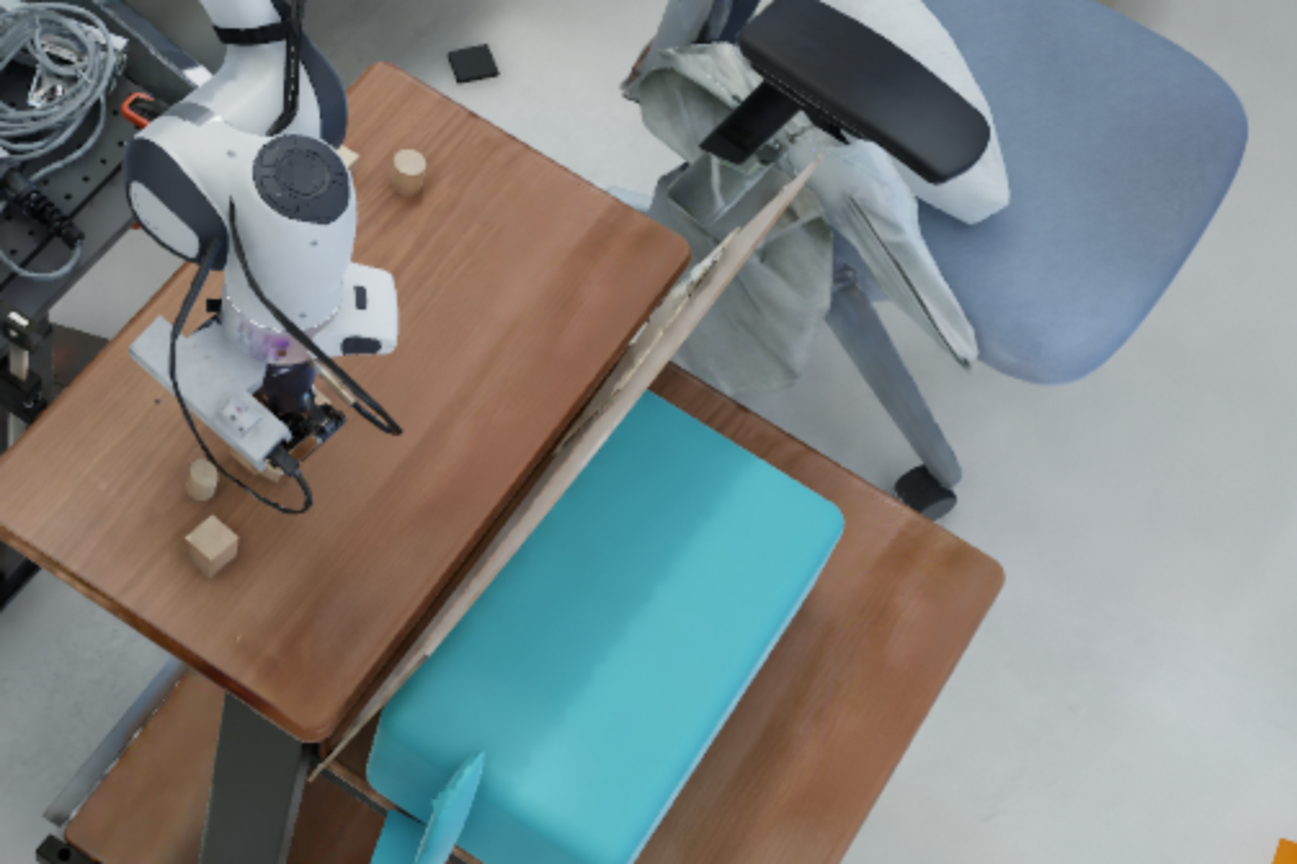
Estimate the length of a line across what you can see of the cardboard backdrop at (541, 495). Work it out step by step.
Real size ≈ 65.2 cm
Opposite edges: (324, 768), (804, 167)
Apparent size = √((804 - 324)² + (768 - 167)²) = 769 px
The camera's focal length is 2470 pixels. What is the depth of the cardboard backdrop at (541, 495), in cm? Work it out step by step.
Depth = focal length · real size / apparent size = 2470 · 65.2 / 769 = 209.4 cm
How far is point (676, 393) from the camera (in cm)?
229.0
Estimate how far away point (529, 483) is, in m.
2.209
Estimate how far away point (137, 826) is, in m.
2.559
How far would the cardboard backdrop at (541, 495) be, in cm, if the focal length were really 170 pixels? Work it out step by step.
Depth = focal length · real size / apparent size = 170 · 65.2 / 769 = 14.4 cm
